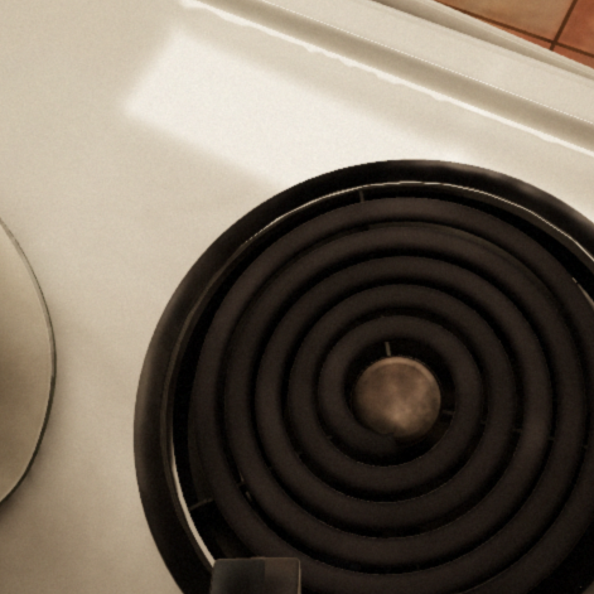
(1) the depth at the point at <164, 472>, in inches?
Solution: Estimated at 13.1in.
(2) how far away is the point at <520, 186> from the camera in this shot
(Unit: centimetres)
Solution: The camera is 35.0cm from the point at <520, 186>.
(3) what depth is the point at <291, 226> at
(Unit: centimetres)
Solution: 35.9cm from the camera.
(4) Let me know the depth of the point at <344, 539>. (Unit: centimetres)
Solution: Estimated at 31.0cm.
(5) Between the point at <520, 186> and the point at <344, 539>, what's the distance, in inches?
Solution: Around 5.6in, point to point.
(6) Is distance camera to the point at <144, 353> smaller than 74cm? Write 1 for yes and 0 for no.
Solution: 1
